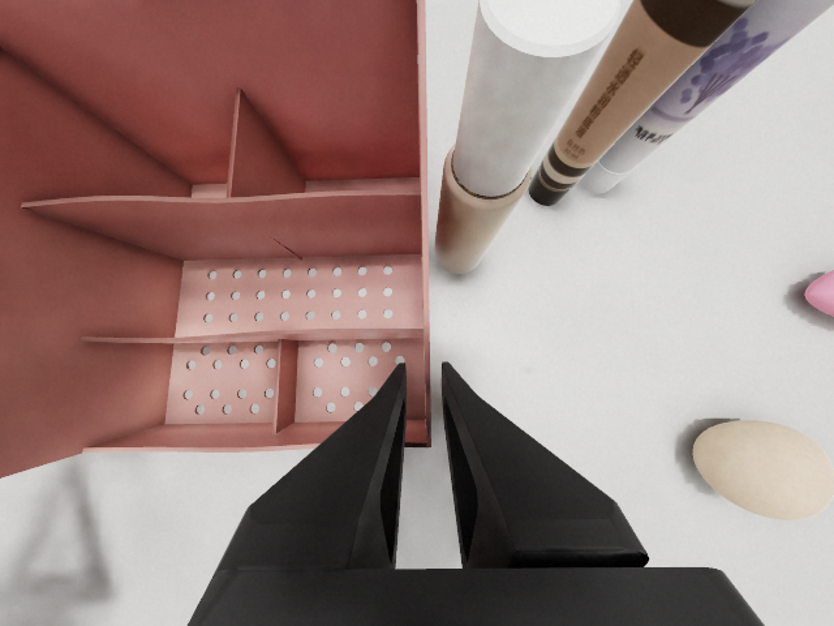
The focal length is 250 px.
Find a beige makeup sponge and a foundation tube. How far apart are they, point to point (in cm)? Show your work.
Beige makeup sponge: pixel (790, 489), depth ≈ 10.5 cm
Foundation tube: pixel (644, 76), depth ≈ 9.0 cm
Difference in the image plane ≈ 17.6 cm
Depth difference = 10.5 - 9.0 = 1.5 cm
Total distance = √(difference in the image plane² + depth difference²) = √(17.6² + 1.5²) = 17.7 cm
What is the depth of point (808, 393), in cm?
14.6
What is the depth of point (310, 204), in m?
0.100
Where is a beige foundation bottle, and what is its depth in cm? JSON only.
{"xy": [460, 227], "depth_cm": 10.1}
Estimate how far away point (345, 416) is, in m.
0.148
